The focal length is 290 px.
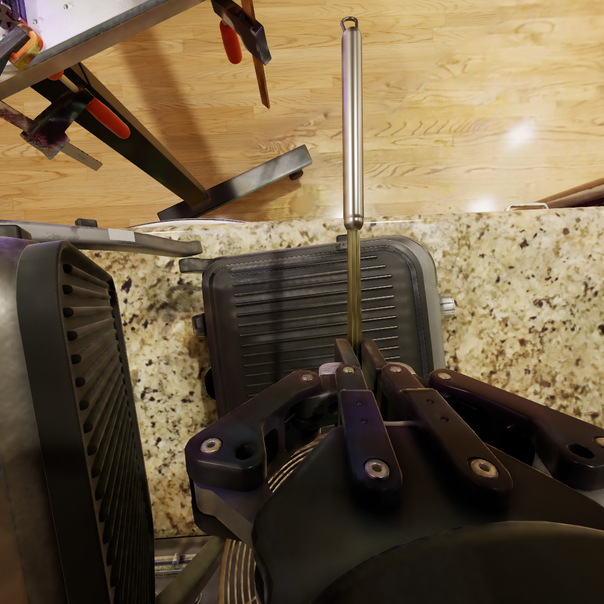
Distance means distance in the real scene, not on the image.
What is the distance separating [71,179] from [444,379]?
166.3 cm

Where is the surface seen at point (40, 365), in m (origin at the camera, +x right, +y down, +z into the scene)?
(-0.091, 0.022, 0.100)

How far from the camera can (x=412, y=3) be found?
122.5 cm

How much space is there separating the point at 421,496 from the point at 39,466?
0.13 meters

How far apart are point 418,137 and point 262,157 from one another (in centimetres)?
68.4

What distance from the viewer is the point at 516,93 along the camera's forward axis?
4.084 feet

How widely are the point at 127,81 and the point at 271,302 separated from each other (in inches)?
59.81

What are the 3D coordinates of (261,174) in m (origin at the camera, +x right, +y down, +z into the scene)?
(-0.153, -0.476, 1.074)

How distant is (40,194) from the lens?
126.2 cm

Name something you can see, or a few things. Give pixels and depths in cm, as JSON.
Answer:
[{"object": "metal wire skimmer spoon", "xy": [353, 166], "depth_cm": 16.0}]

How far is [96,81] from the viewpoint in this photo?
49.6 cm

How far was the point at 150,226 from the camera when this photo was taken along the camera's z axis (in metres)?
0.47

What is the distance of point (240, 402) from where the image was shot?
1.004ft

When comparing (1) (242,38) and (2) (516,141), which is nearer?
(1) (242,38)

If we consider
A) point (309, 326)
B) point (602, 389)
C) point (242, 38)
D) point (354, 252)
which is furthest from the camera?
point (242, 38)

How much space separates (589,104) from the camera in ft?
4.09

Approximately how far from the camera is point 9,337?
10.0 centimetres

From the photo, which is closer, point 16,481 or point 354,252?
point 16,481
